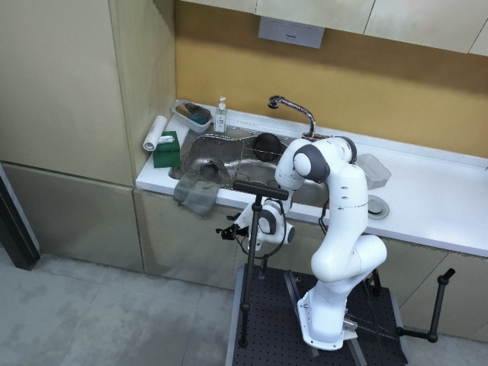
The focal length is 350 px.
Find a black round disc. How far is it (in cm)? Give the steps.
Position in the image: (265, 139)
Edge pixels: (256, 137), (276, 157)
Size in the image = sqrt((276 - 256)**2 + (157 - 137)**2) = 28 px
True size ~ 15.6 cm
Depth = focal length * true size / size in the image = 350 * 15.6 / 28 = 195.0 cm
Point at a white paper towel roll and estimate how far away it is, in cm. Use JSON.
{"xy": [152, 140], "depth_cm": 151.2}
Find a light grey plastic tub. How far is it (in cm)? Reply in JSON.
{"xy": [191, 123], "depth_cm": 186.6}
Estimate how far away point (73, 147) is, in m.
1.506
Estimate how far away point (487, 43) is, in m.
1.251
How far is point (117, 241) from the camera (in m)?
1.948
